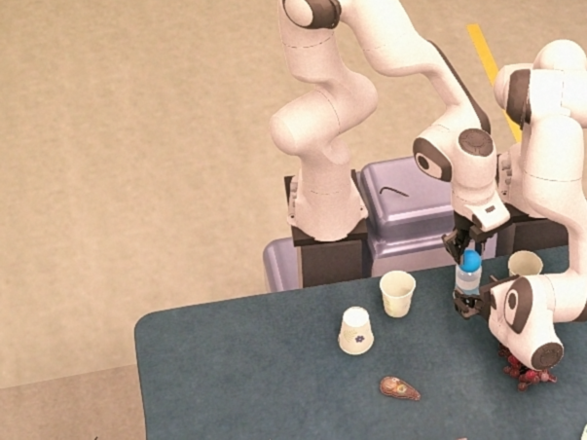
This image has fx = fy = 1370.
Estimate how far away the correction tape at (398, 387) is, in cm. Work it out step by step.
Physical size ≈ 8.1 cm
Opposite edges: (380, 383), (418, 393)
Size in the image = √((418 - 380)² + (393 - 383)²) = 39 px
Distance from the camera = focal length · physical size / size in the image = 1370 · 8.1 / 39 = 284.5 cm
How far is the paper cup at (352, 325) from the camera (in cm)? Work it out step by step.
Physical size ≈ 10.2 cm
Opposite edges: (348, 308), (359, 354)
Size in the image = √((359 - 348)² + (354 - 308)²) = 47 px
Distance from the camera = focal length · physical size / size in the image = 1370 · 10.2 / 47 = 297.3 cm
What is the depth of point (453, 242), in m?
2.821
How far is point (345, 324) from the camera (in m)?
2.870
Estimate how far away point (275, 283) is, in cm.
362.9
